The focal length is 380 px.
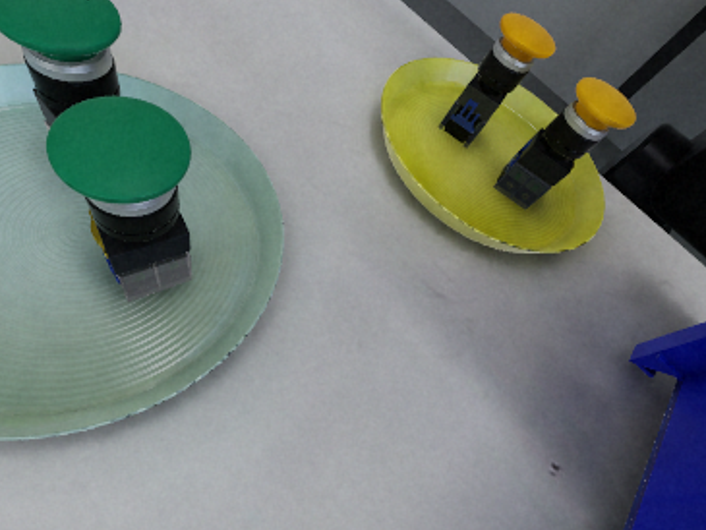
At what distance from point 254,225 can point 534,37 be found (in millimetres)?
206

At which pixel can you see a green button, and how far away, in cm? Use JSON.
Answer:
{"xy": [43, 18], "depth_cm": 12.4}

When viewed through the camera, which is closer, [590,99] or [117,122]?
[117,122]

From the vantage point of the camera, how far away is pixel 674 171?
458mm

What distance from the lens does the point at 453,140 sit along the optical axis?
31.2 centimetres

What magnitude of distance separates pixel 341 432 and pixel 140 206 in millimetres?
126

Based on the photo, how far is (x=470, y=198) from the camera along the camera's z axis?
284 mm

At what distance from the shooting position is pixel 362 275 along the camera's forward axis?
219 mm

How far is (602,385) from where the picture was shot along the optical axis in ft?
0.793

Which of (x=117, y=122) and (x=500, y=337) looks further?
(x=500, y=337)

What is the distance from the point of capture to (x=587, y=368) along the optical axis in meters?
0.244

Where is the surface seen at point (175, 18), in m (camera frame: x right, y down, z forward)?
(-0.128, -0.171, 0.274)

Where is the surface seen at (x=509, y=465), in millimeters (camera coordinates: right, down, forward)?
(78, 104, 191)

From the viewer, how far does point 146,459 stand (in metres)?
0.135

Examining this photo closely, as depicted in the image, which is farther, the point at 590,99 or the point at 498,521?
the point at 590,99

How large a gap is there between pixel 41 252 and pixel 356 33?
11.90 inches

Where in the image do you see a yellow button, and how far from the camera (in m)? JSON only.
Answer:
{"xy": [482, 105], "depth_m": 0.286}

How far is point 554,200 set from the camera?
1.045ft

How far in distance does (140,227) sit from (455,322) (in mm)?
173
